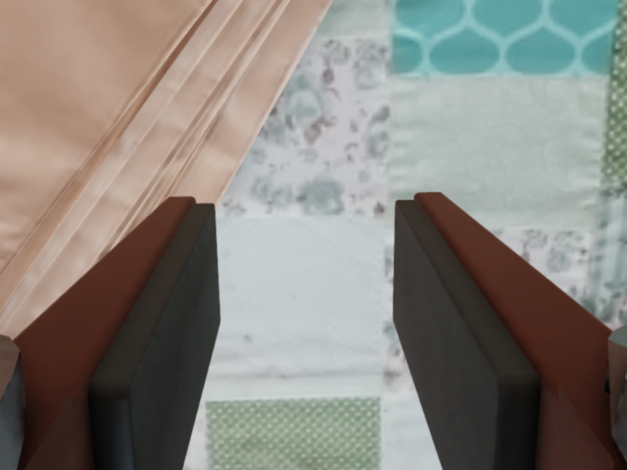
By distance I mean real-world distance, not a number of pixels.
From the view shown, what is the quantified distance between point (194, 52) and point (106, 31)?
1.18 inches

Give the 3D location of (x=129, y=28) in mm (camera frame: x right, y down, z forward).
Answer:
(-58, -64, 230)

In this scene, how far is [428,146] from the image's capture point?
0.300 m

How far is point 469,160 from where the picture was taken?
0.990 ft

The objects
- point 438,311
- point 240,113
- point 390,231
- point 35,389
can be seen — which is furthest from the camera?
point 390,231

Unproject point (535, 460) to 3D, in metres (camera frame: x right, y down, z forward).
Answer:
(0.016, 0.017, 0.055)

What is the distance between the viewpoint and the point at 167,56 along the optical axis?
232 millimetres

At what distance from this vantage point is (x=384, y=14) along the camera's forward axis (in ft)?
0.942

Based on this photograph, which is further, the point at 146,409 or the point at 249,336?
the point at 249,336

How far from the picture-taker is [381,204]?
0.306 m

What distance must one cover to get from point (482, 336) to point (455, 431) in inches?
0.50

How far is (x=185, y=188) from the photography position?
11.36 inches

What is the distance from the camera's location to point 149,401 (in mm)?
60

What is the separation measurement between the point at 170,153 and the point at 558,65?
0.510 feet

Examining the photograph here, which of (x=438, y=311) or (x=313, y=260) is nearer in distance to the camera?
(x=438, y=311)

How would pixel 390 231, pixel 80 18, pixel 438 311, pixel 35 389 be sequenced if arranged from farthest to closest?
pixel 390 231 → pixel 80 18 → pixel 438 311 → pixel 35 389

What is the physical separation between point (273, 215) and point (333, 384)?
81 millimetres

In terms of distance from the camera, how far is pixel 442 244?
0.087 m

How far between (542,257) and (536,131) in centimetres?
5.3

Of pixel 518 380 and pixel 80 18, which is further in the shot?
pixel 80 18

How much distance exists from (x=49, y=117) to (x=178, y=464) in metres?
0.186

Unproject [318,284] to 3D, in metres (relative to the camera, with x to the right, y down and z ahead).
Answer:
(0.002, 0.021, 0.314)

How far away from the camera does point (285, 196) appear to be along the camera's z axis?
0.304 metres
